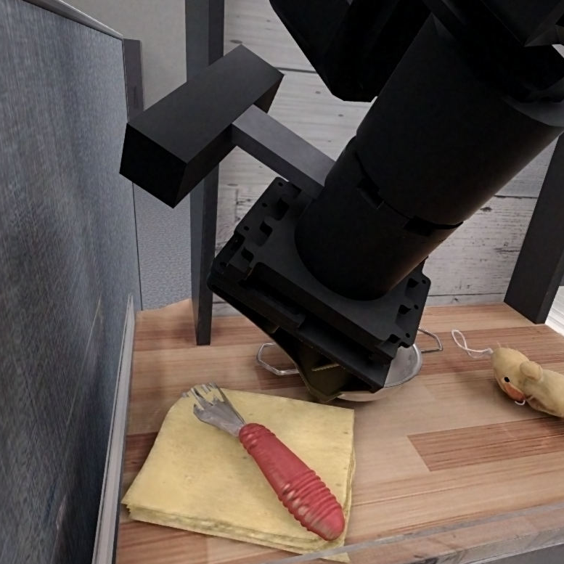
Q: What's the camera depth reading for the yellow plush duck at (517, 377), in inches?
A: 12.7
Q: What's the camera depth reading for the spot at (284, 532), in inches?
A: 8.4
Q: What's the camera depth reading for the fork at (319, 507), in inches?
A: 8.6
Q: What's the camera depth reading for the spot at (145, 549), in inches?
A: 8.3
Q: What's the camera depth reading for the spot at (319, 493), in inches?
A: 8.8
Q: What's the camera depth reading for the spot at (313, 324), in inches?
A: 8.6
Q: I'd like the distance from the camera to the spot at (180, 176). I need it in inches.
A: 6.8
